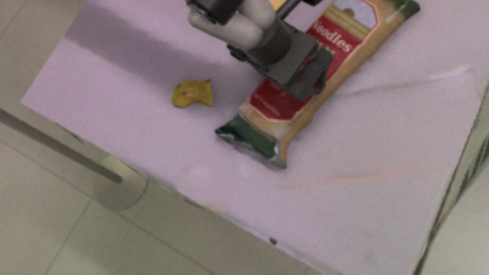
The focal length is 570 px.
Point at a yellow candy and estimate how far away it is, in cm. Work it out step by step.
Pixel: (179, 99)
Edges: (172, 95), (212, 93)
Span in pixels = √((212 - 172)² + (95 - 93)²) = 40 px
Real span ≈ 5.8 cm
Depth = focal length · real span / span in pixels = 570 · 5.8 / 40 = 82.7 cm
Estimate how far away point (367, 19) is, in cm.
76.2
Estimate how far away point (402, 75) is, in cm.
75.3
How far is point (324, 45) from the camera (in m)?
0.756
